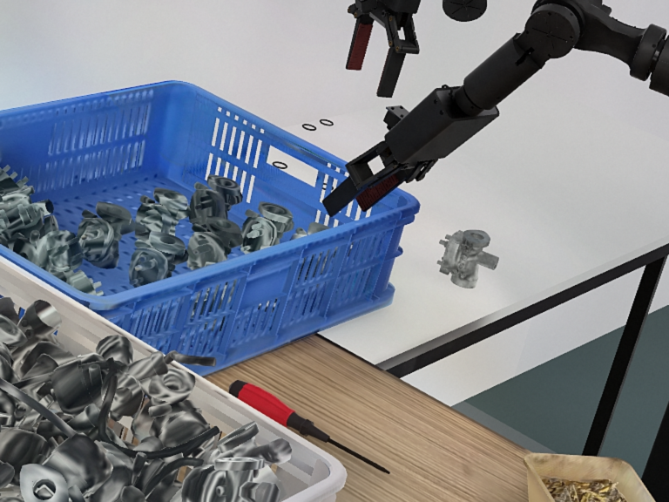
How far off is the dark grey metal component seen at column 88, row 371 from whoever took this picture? About 168 centimeters
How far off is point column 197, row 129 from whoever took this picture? About 247 centimeters
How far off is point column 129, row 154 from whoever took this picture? About 243 centimeters
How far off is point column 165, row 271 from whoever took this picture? About 214 centimeters
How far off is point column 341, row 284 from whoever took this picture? About 222 centimeters
